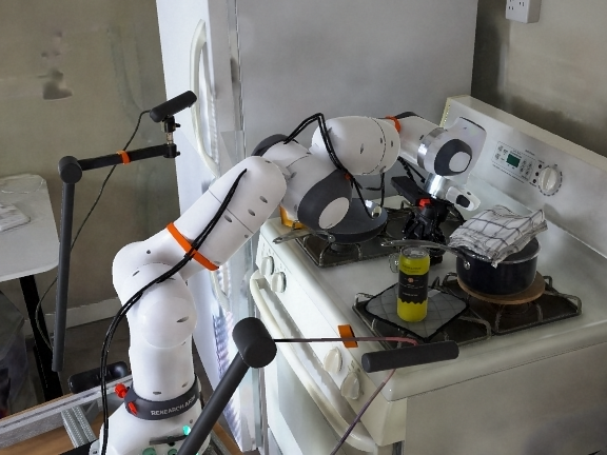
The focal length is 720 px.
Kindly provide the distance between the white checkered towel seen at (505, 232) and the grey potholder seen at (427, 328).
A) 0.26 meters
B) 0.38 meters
A
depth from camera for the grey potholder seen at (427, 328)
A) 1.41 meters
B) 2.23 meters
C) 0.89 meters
A
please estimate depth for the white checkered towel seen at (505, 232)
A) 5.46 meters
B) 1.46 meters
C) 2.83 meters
B
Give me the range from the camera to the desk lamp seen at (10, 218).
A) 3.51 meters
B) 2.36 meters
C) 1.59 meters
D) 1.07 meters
B
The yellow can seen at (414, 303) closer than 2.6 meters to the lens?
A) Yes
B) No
A
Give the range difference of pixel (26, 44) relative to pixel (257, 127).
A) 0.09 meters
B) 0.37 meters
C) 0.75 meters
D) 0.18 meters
C
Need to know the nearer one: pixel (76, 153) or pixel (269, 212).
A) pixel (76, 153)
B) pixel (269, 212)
B
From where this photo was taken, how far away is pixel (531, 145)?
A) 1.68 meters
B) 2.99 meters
A
